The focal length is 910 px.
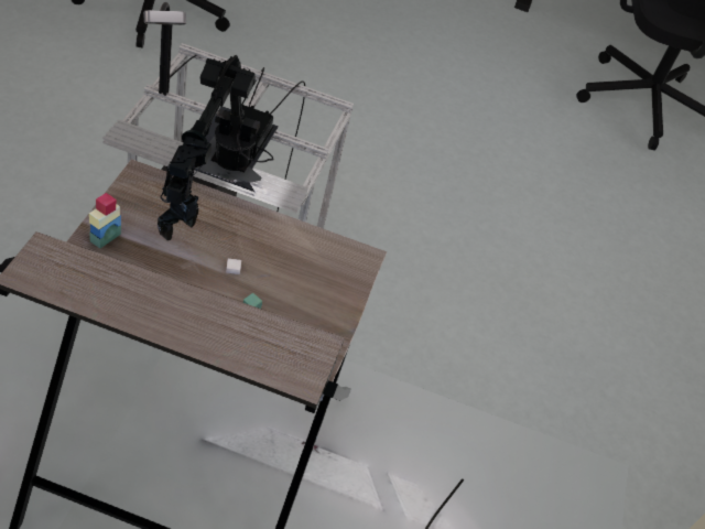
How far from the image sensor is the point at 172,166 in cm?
171.3

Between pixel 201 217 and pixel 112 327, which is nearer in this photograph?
pixel 112 327

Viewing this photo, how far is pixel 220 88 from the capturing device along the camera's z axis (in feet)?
6.05

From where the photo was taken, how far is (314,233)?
2.10 meters

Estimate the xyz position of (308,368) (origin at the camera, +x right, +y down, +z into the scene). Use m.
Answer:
(-0.080, 0.191, 1.678)

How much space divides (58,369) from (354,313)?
727mm

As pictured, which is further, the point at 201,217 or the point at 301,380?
the point at 201,217

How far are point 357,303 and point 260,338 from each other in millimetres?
337

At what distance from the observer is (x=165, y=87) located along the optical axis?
2310 mm

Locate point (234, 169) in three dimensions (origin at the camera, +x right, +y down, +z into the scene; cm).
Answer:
(-28.3, -22.7, 217.9)

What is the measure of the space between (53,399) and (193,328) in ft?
2.14

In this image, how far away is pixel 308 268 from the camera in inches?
79.60

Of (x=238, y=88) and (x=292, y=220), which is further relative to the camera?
(x=292, y=220)

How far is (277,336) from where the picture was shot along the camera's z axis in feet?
5.62

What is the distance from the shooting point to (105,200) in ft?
6.16

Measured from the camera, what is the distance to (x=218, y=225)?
6.748 ft

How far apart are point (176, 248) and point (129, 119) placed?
0.47 metres
